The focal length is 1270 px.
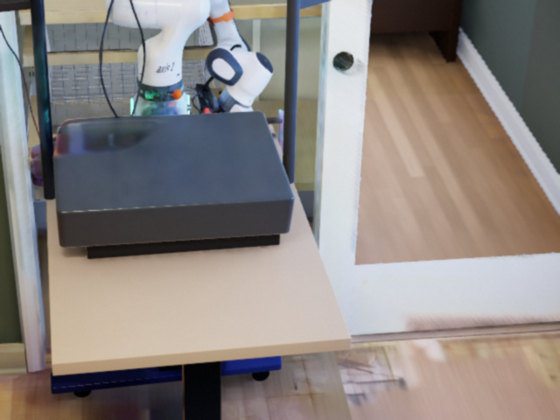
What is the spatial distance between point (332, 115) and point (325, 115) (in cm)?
2.0

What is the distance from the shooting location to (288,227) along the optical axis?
286.6 centimetres

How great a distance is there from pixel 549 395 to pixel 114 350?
1.714 meters

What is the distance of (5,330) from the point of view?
3.779 m

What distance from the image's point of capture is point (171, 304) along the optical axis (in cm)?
271.2

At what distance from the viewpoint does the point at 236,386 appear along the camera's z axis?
381.3cm

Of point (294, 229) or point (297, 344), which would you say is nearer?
point (297, 344)

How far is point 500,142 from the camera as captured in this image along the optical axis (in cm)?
371.7

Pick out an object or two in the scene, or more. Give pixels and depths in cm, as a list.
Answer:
- door (319,123): 364.5 cm
- black case (184,183): 282.2 cm

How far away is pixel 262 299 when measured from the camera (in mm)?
2734

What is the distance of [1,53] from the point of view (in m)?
3.309

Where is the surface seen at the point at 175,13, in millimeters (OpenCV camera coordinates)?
(-254, -478, 3086)

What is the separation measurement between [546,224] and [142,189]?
5.169 feet

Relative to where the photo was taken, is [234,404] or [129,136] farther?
[234,404]

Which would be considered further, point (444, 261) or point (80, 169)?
point (444, 261)

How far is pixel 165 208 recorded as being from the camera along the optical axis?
274.2cm

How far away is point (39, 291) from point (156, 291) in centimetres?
113.6

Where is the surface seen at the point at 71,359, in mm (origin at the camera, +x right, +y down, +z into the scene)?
(-418, 299, 2540)
